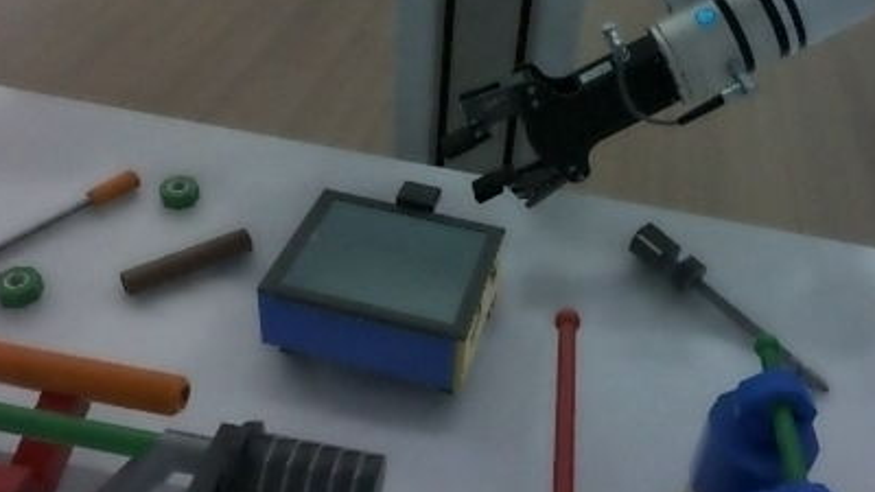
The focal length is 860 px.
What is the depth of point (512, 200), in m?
0.683
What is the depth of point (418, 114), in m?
0.940
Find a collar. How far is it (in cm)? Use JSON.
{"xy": [25, 287], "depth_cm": 53.8}
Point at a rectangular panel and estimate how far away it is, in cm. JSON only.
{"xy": [351, 296], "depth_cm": 49.3}
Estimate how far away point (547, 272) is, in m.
0.619
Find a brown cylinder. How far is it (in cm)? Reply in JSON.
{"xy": [195, 261], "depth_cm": 57.1}
